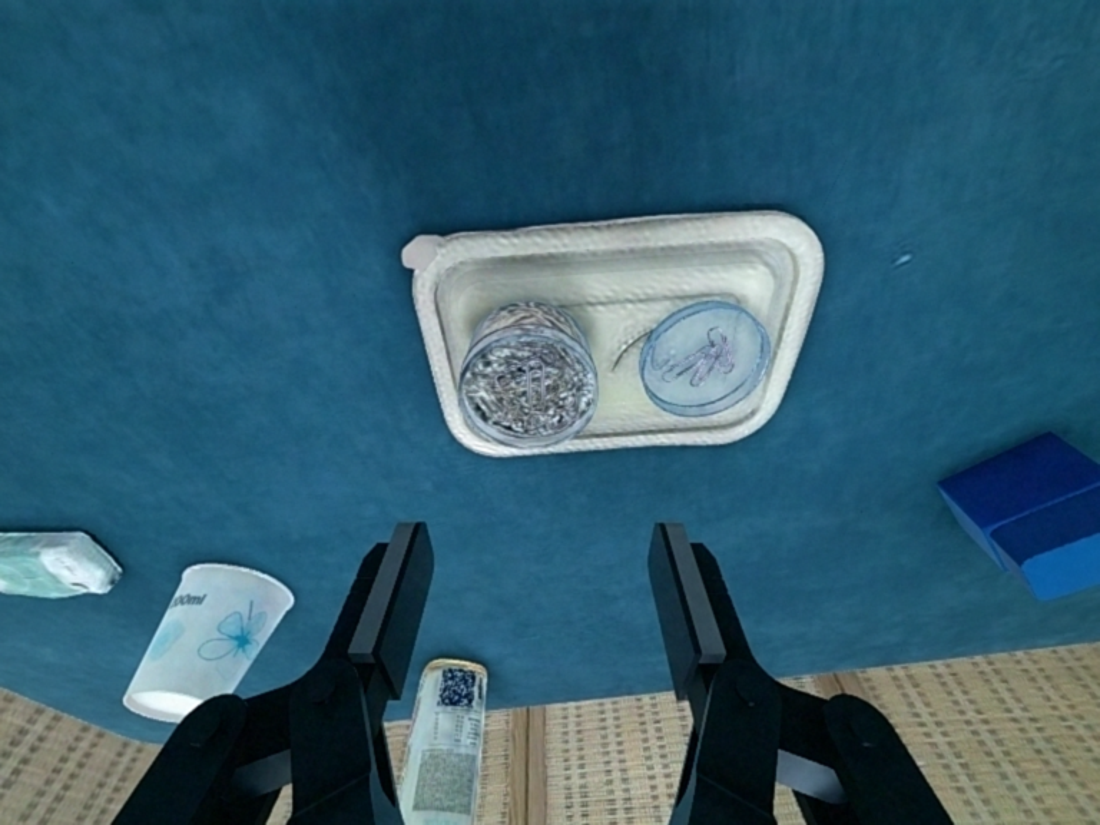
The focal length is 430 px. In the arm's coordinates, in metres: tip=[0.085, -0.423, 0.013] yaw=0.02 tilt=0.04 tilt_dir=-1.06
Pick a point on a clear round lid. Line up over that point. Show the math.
Clear round lid: at (679, 331)
Going straight down, the gripper lands at: (539, 385)
Error right in the image ≈ 0.066 m
Error up in the image ≈ 0.013 m
Image right, in the arm's axes = (cos(yaw), sin(yaw)) = (cos(0.02), sin(0.02)) = (1.000, 0.020)
Image up, in the arm's axes = (-sin(yaw), cos(yaw)) = (-0.020, 1.000)
Move = error right × image right + error up × image up = 0.066 × (1.000, 0.020) + 0.013 × (-0.020, 1.000) = (0.066, 0.014) m
New position = tip + move = (0.085, -0.423) + (0.066, 0.014) = (0.151, -0.409) m
Distance to move = √(0.066² + 0.014²) = 0.067 m
Lined up before moving (within 0.02 m)? 0.067 ≥ 0.02, so no
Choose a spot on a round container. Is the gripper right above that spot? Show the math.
Round container: at (547, 315)
Going straight down, the gripper lands at: (539, 385)
Error right in the image ≈ 0.005 m
Error up in the image ≈ 0.028 m
Image right, in the arm's axes = (cos(yaw), sin(yaw)) = (cos(0.02), sin(0.02)) = (1.000, 0.020)
Image up, in the arm's axes = (-sin(yaw), cos(yaw)) = (-0.020, 1.000)
Move = error right × image right + error up × image up = 0.005 × (1.000, 0.020) + 0.028 × (-0.020, 1.000) = (0.004, 0.028) m
New position = tip + move = (0.085, -0.423) + (0.004, 0.028) = (0.089, -0.395) m
Distance to move = √(0.004² + 0.028²) = 0.028 m
Lined up (within 0.02 m)? 0.028 ≥ 0.02, so no
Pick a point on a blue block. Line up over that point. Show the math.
Blue block: at (1040, 523)
Going straight down, the gripper lands at: (539, 385)
Error right in the image ≈ 0.273 m
Error up in the image ≈ -0.087 m
Image right, in the arm's axes = (cos(yaw), sin(yaw)) = (cos(0.02), sin(0.02)) = (1.000, 0.020)
Image up, in the arm's axes = (-sin(yaw), cos(yaw)) = (-0.020, 1.000)
Move = error right × image right + error up × image up = 0.273 × (1.000, 0.020) + (-0.087) × (-0.020, 1.000) = (0.275, -0.082) m
New position = tip + move = (0.085, -0.423) + (0.275, -0.082) = (0.360, -0.505) m
Distance to move = √(0.275² + (-0.082)²) = 0.287 m
Lined up before moving (within 0.02 m)? 0.287 ≥ 0.02, so no
